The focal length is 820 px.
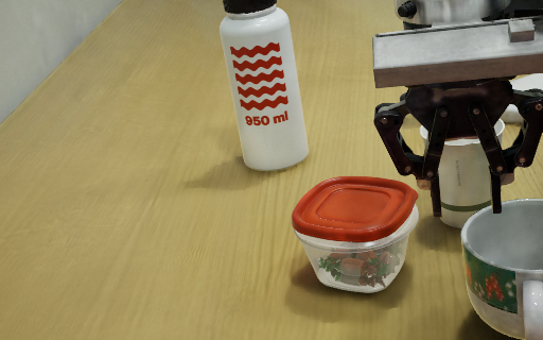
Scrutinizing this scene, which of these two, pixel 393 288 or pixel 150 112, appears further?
pixel 150 112

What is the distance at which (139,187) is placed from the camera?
3.682 ft

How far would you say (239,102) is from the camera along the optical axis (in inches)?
42.30

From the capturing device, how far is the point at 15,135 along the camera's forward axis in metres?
1.384

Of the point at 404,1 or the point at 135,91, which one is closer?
the point at 404,1

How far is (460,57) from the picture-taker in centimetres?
54.7

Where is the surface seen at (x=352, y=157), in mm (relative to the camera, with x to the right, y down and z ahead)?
(109, -16, 1103)

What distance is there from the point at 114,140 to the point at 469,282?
72.8 cm

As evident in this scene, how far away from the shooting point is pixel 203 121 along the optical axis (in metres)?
1.308

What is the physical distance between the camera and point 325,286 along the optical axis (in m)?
0.839

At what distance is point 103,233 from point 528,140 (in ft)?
1.834

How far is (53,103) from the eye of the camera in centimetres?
150.6

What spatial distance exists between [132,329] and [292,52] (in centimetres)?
42.6

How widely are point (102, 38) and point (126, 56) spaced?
19.5 centimetres

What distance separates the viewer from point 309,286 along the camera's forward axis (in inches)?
33.22

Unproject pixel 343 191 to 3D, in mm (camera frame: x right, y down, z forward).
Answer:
(74, 23, 854)

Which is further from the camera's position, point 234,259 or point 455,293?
point 234,259
